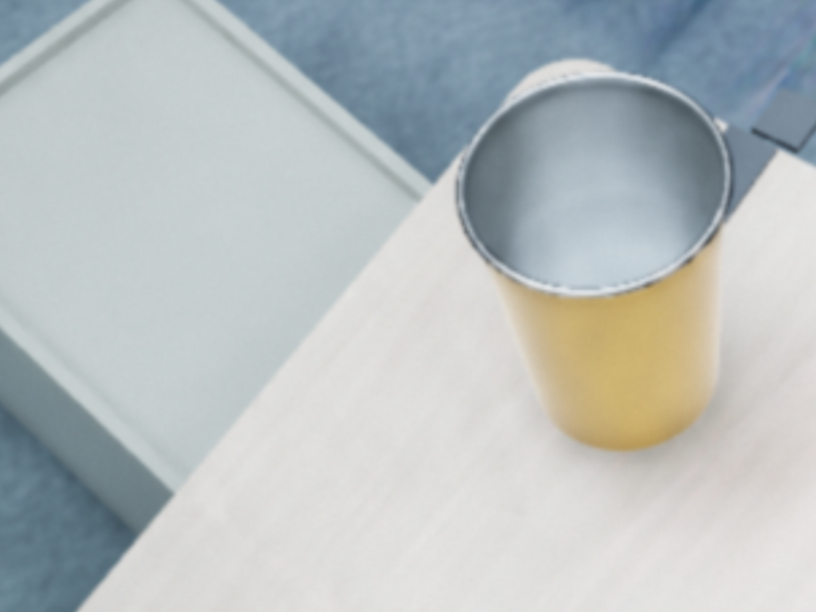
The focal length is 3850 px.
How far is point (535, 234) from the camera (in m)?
1.25
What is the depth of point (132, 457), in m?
1.81
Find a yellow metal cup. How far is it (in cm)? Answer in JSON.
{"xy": [589, 293], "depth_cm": 116.0}
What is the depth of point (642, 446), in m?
1.25
